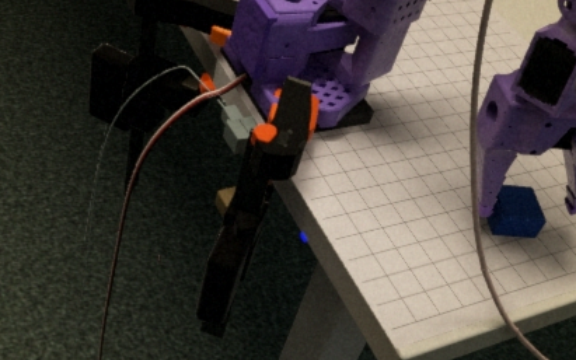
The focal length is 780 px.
**Distance from the blue block near [519, 208] to the cable near [199, 100]? Give it in mm.**
233 mm

**Please tell me the depth of the blue block near [519, 208] as seen from the camera. Give it in mm.**
513 mm

**camera to the cable near [199, 100] distance pls
Give it in mm.**
561 mm

**Guess how far the clamp near [247, 205] is from the lens. Give it in mm.**
528 mm

**What's the distance to the spot at pixel [195, 63] from the camera position? Give it in mm.**
1769 mm

